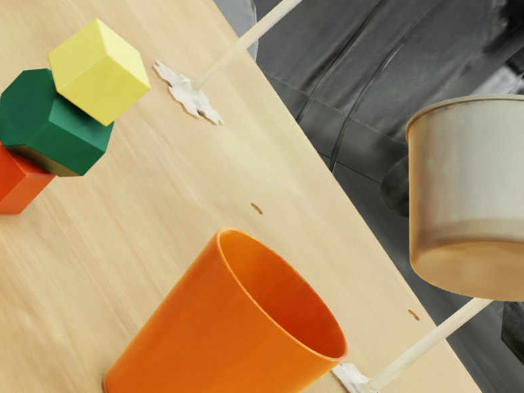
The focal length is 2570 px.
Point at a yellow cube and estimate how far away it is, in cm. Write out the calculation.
Position in the image: (76, 66)
Edge pixels: (69, 38), (128, 108)
Apparent size = √((128 − 69)² + (108 − 38)²) = 92 px
Actual size ≈ 4.3 cm
Distance from the camera = focal length × actual size ÷ apparent size = 2570 × 4.3 ÷ 92 = 120.1 cm
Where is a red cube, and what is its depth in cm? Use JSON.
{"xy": [1, 169], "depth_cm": 115.0}
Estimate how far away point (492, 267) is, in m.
1.02
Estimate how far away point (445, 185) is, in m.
1.01
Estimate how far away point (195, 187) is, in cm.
140.1
